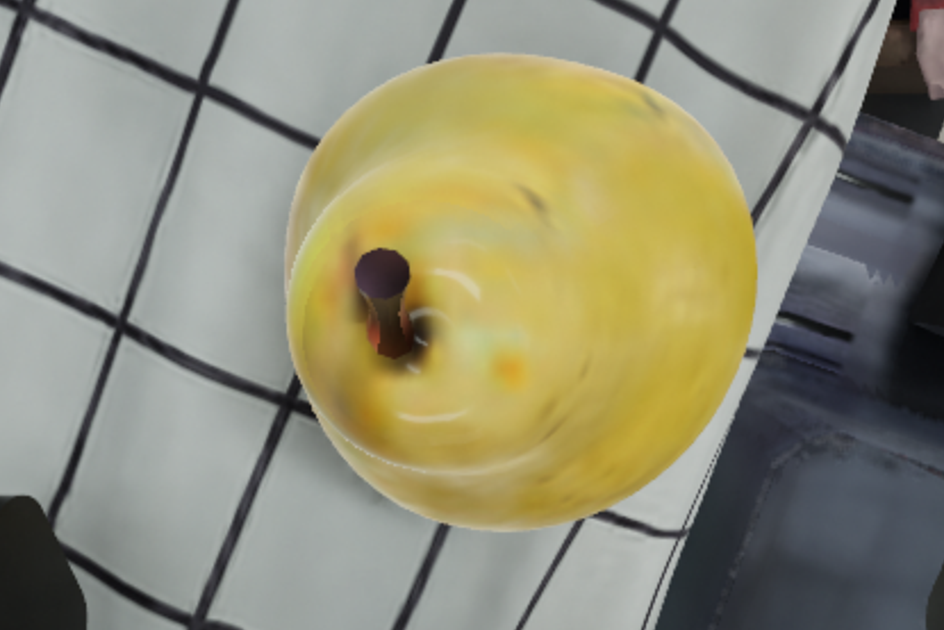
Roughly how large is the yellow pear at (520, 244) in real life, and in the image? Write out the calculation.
True size: about 6.7 cm
Edge pixels: (520, 54), (520, 529)
Size in pixels = 529 - 54 = 475 px
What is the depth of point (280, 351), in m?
0.17
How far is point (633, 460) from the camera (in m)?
0.12
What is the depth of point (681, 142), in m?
0.12
